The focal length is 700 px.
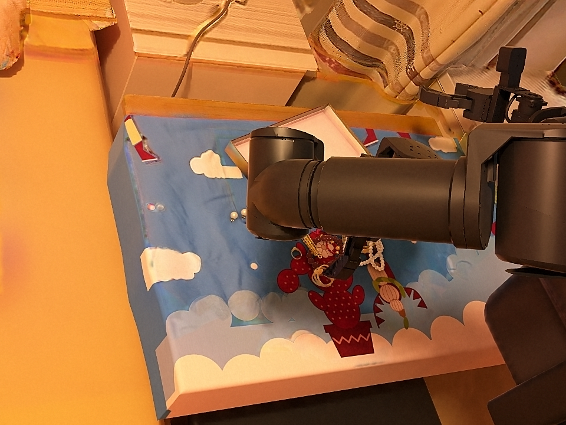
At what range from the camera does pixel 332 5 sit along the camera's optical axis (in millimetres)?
1965

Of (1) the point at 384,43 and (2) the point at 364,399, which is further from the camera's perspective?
(1) the point at 384,43

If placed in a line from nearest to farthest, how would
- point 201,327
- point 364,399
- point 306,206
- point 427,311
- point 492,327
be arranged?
point 306,206
point 492,327
point 201,327
point 427,311
point 364,399

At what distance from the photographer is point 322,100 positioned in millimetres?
2088

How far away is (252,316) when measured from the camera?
1.208m

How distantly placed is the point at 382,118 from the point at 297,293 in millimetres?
575

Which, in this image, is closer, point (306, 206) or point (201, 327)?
point (306, 206)

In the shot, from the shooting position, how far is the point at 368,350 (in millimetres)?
1270

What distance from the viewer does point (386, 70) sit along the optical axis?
1.956 meters

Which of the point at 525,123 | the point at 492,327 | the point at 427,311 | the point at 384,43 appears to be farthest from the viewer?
the point at 384,43

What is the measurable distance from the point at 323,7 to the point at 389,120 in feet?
2.623

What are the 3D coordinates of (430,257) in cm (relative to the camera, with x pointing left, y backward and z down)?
(-30.9, -147.0, 9.4)

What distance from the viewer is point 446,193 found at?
0.666 m

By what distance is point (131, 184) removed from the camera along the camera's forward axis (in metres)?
1.264

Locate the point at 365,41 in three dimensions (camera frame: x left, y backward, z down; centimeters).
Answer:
(-22.5, -191.8, -46.9)

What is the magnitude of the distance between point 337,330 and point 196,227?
31.5cm

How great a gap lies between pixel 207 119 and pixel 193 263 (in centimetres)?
34.3

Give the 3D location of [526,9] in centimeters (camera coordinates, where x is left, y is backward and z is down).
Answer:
(-58.8, -168.5, -48.9)

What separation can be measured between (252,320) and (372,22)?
101.7cm

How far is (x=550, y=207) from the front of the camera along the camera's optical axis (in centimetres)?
62.6

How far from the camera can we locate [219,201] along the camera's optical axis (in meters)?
1.317

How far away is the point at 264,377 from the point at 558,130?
27.26 inches

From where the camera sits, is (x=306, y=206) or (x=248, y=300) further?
(x=248, y=300)
